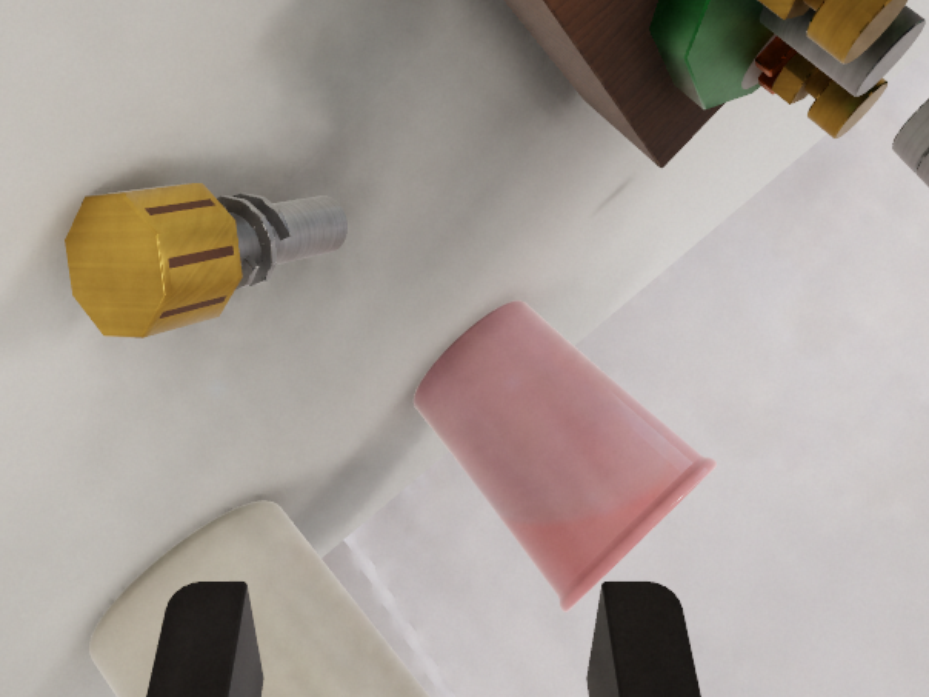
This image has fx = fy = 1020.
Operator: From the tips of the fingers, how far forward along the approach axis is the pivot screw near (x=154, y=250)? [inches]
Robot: About 1.8 inches.
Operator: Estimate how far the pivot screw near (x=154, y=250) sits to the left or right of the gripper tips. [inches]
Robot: Left: 1.4 inches.
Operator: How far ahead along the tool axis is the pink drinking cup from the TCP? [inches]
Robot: About 5.6 inches.
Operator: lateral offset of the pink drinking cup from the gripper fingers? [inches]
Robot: Right: 1.8 inches.
